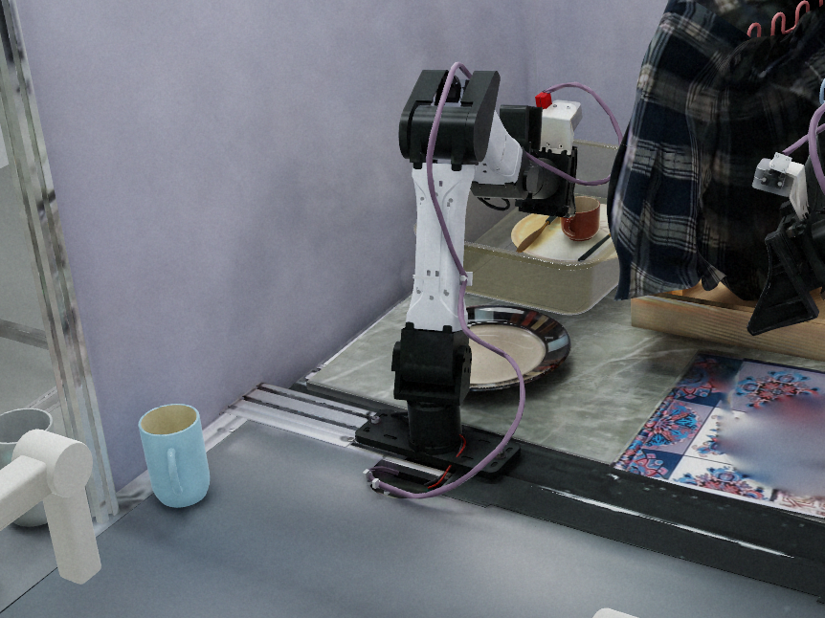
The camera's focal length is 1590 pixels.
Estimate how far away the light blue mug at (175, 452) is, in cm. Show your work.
True size: about 12.1 cm
Edge pixels: (165, 404), (186, 505)
Size in pixels = sqrt((186 - 165)^2 + (505 - 404)^2) = 103 px
Distance = focal length * true size / size in pixels = 1590 * 12.1 / 103 = 186.8 cm
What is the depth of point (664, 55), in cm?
189.5
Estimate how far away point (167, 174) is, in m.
1.874
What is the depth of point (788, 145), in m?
2.048
